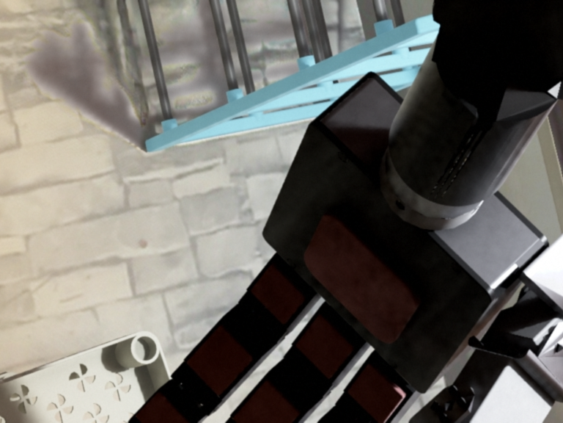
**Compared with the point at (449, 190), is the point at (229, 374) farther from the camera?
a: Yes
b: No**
a

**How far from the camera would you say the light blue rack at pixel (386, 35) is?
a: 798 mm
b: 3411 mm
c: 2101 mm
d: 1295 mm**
d

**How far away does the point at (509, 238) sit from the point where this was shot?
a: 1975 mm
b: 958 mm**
b

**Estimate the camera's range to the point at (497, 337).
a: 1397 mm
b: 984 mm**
b

